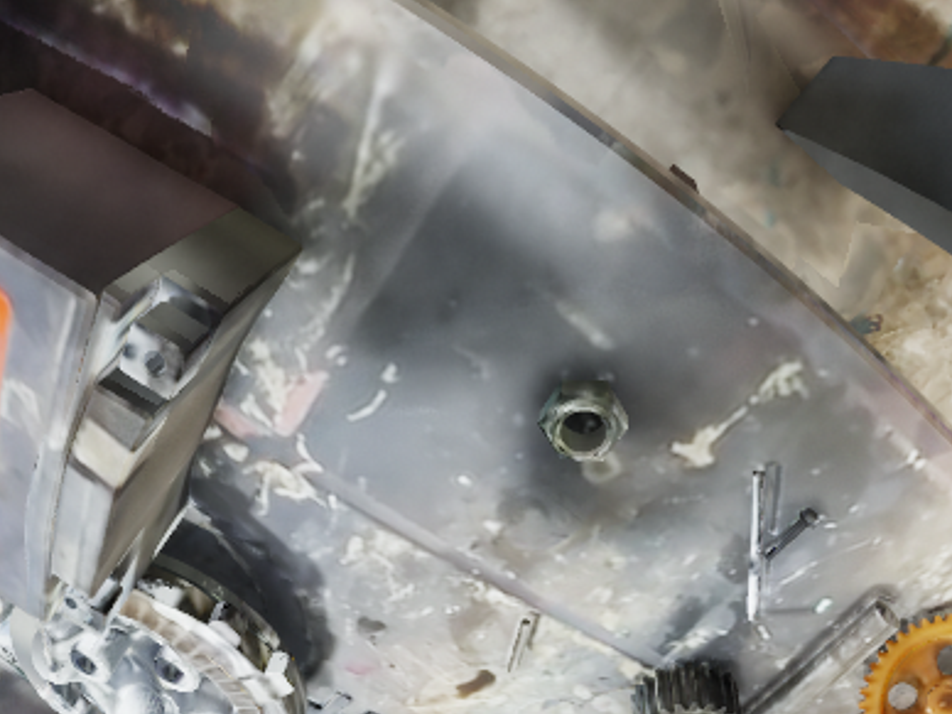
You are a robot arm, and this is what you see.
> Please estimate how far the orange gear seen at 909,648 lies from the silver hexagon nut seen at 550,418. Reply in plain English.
The Euclidean distance from the orange gear seen at 909,648 to the silver hexagon nut seen at 550,418 measures 14.9 cm.
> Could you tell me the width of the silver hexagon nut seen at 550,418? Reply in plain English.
Edge to edge, the silver hexagon nut seen at 550,418 spans 2.2 cm.
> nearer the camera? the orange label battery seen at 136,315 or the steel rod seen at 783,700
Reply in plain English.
For the orange label battery seen at 136,315 versus the steel rod seen at 783,700, closer to the camera is the orange label battery.
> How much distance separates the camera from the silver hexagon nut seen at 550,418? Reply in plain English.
Looking through the camera, the silver hexagon nut seen at 550,418 is about 18.5 cm away.
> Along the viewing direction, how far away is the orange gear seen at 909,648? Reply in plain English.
In camera coordinates, the orange gear seen at 909,648 has a depth of 22.6 cm.
